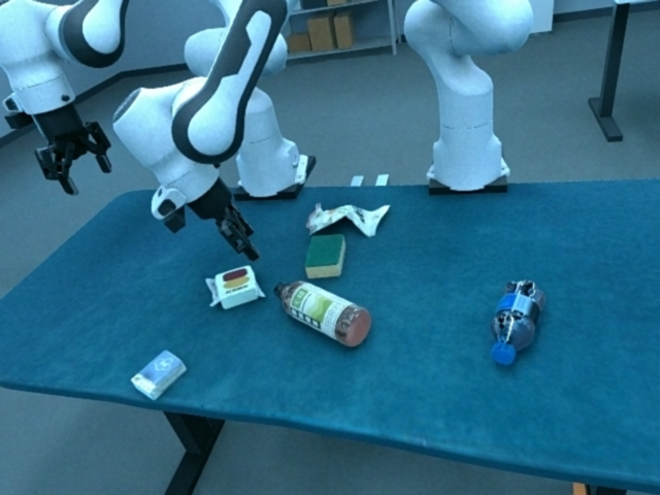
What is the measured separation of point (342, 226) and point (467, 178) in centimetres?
29.6

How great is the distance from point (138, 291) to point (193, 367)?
29.1 cm

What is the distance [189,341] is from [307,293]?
23.7cm

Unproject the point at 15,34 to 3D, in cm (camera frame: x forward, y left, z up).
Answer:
(78.3, 51.1, 34.6)

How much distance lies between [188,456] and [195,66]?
1.12 metres

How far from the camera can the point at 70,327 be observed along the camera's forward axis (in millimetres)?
949

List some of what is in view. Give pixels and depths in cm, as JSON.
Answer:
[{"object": "white snack packet", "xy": [229, 290], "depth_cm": 90.5}, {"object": "drink bottle", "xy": [302, 299], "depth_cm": 80.0}]

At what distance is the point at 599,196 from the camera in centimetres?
99.4

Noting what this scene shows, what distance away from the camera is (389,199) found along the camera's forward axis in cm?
113.4

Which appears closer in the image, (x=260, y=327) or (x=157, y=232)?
(x=260, y=327)

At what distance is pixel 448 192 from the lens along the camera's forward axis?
3.616 ft

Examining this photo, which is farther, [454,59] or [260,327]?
[454,59]

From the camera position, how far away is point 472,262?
894 mm

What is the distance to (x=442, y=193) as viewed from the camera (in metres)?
1.11

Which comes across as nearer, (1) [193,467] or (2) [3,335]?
(2) [3,335]

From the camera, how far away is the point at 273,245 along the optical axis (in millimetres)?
1059

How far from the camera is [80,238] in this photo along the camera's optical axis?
49.11 inches

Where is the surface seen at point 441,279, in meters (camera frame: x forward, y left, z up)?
(0.870, -0.202, -0.059)
